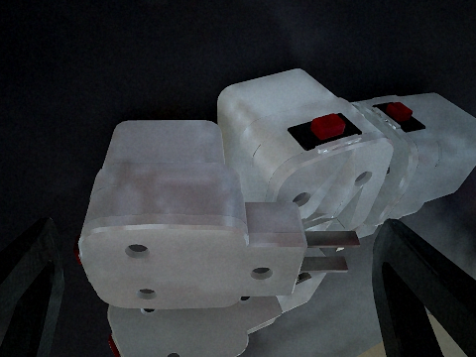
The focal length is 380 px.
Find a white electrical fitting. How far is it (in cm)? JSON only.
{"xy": [167, 257], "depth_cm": 10.1}
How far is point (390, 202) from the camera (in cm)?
15.0
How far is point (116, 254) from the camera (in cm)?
10.0
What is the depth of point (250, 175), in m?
0.120
